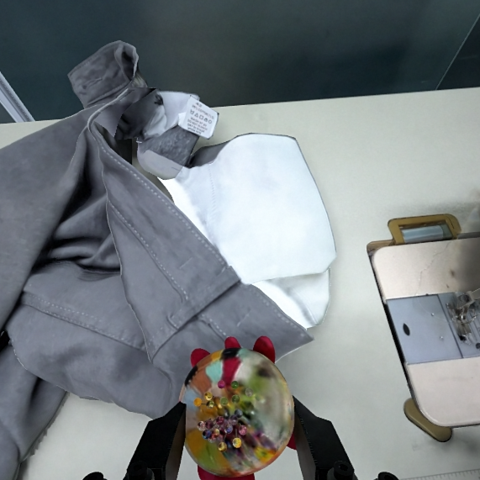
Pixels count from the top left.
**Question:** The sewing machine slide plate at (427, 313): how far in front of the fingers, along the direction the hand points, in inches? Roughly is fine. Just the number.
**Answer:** 5

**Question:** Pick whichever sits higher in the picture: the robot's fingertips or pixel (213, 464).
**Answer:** the robot's fingertips

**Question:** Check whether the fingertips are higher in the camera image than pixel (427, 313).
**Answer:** no

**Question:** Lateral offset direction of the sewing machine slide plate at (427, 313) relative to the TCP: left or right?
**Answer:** right

